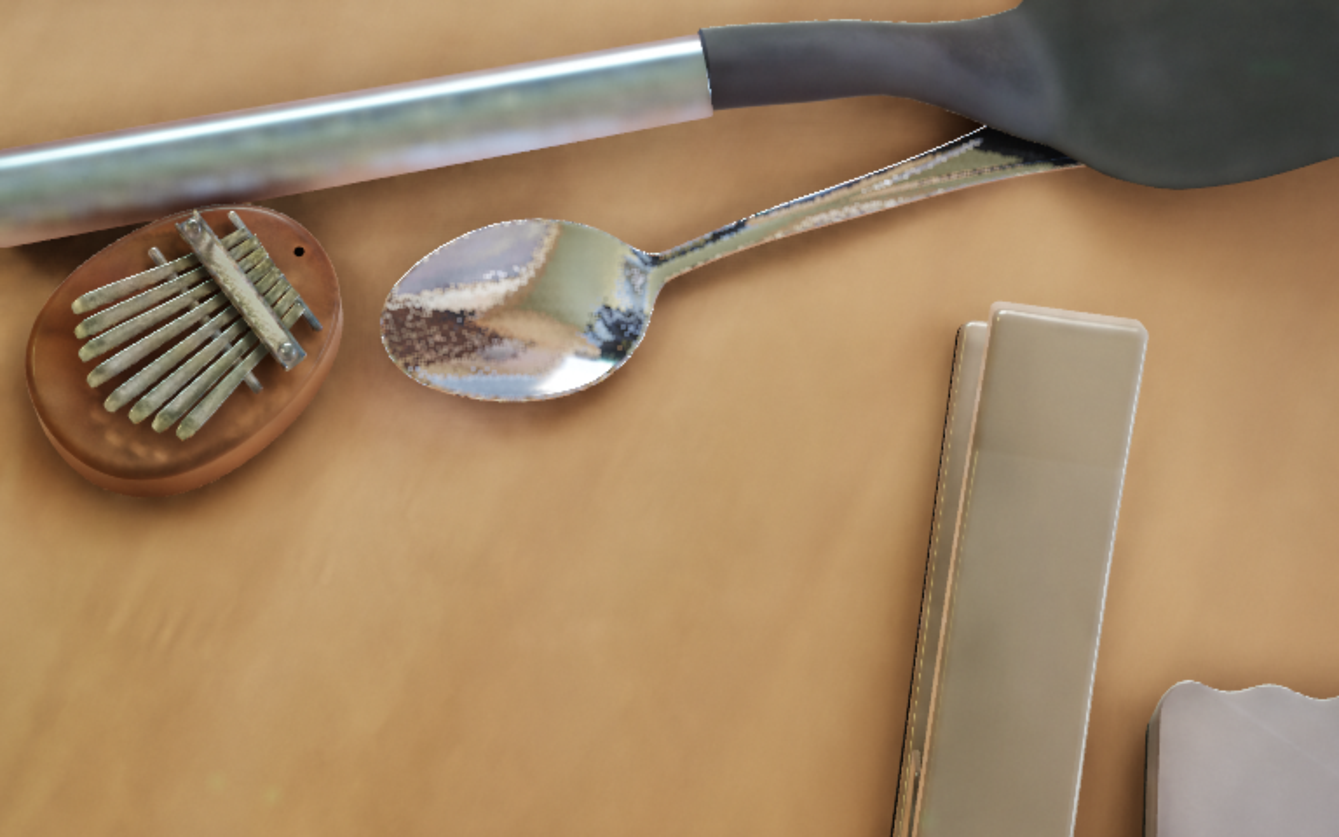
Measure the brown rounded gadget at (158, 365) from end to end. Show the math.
Actual size ~ 7.1 cm
Edges: (49, 439), (325, 254)
Size in pixels = sqrt((325 - 49)**2 + (439 - 254)**2) = 332 px
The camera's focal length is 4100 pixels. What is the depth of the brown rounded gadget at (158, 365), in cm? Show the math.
Distance = focal length * actual size / size in pixels = 4100 * 7.1 / 332 = 87.7 cm
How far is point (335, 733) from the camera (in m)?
0.86
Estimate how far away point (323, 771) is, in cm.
86.1
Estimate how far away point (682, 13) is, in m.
0.92
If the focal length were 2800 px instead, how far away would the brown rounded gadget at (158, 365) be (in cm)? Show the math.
Distance = focal length * actual size / size in pixels = 2800 * 7.1 / 332 = 59.9 cm
